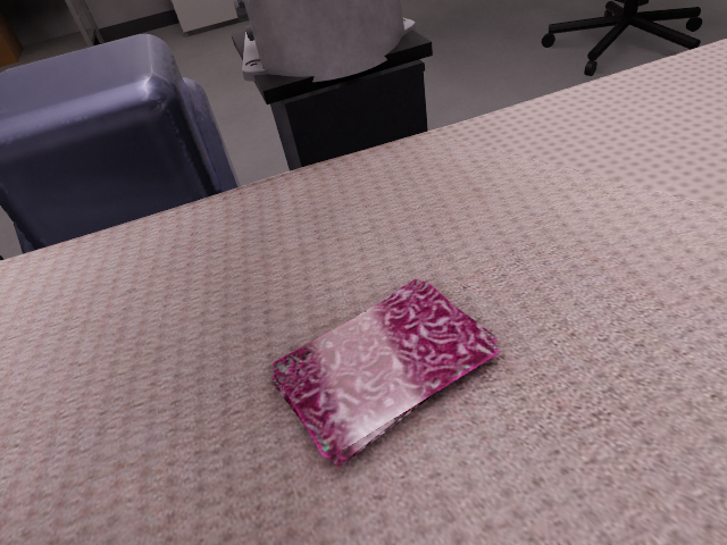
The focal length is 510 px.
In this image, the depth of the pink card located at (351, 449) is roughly 20 cm.
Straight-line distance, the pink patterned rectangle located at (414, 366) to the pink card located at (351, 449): 4 cm.
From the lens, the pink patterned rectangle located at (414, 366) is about 22 cm away.
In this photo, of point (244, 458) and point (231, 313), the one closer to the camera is point (244, 458).
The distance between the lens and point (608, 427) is 19 cm.
